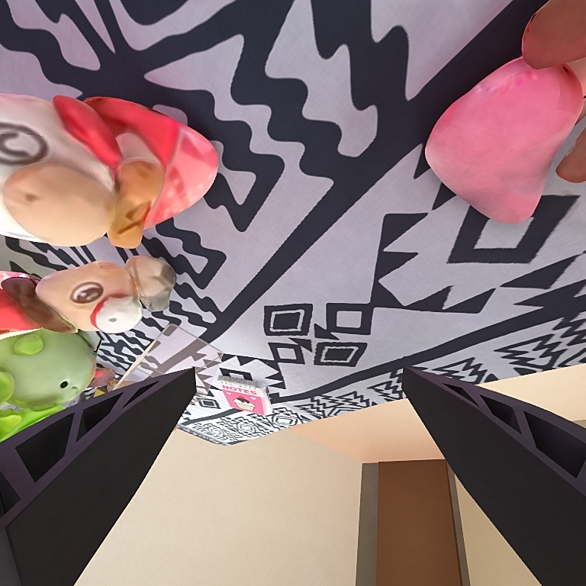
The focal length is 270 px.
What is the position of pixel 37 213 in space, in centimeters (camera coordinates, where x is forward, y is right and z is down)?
(11.0, -10.4, -3.2)

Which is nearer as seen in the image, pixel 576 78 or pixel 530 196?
pixel 576 78

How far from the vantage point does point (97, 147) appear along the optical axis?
11.5cm

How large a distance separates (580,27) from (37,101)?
18.6 centimetres

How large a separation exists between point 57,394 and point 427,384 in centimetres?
50.4

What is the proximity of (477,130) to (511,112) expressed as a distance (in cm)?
1.2

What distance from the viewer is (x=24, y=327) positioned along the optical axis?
196 millimetres

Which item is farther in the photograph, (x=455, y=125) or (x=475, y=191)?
(x=475, y=191)

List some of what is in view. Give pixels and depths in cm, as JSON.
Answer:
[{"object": "doll", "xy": [483, 144], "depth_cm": 11.2}, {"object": "plush toy", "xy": [62, 292], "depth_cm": 18.7}, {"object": "pink notebook", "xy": [238, 394], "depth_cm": 47.6}]

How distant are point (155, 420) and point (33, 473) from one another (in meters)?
0.028

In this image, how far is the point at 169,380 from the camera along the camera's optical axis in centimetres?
9.7

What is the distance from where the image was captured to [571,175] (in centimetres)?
11.4

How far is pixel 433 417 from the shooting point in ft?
0.306

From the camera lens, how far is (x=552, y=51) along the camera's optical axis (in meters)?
0.088

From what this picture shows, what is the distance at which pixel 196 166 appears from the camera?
164 mm

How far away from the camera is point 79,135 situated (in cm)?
11.0

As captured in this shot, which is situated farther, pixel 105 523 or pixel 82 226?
pixel 82 226

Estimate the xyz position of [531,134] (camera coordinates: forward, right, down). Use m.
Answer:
(0.101, 0.090, -0.059)
